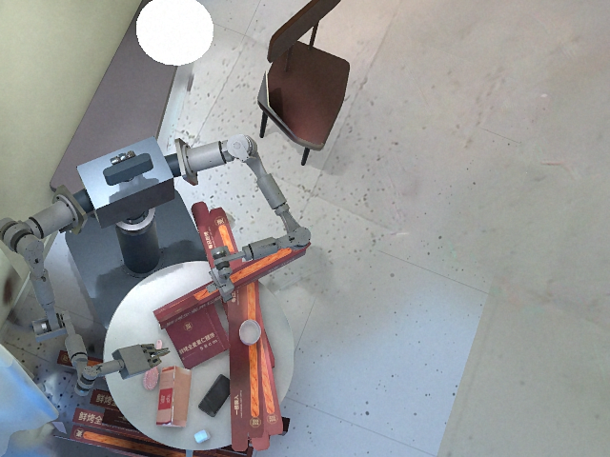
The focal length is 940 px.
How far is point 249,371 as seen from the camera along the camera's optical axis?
338.3 cm

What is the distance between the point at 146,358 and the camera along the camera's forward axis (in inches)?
123.91

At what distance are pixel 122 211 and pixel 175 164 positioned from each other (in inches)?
9.42

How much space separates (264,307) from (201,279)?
25.7 cm

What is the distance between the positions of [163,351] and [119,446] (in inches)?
28.12

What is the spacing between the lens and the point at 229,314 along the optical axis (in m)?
3.438

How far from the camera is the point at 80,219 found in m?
3.036

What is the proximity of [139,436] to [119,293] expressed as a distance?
0.599m

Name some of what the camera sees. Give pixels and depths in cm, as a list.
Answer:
- long maroon packaging [270, 392]: 337.1 cm
- white paper cup [252, 332]: 342.5 cm
- chair [295, 88]: 413.3 cm

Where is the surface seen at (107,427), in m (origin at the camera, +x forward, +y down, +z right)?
(3.800, 0.806, -0.803)

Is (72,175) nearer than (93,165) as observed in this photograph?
No

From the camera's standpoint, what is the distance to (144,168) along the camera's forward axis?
2.897 metres

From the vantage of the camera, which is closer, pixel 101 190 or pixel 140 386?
pixel 101 190

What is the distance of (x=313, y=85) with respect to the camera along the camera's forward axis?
414.7 centimetres

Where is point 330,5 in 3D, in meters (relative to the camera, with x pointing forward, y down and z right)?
(3.911, -0.933, 0.105)

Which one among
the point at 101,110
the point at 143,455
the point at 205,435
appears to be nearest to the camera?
the point at 205,435

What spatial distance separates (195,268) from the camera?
11.535ft

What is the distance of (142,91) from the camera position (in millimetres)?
4034
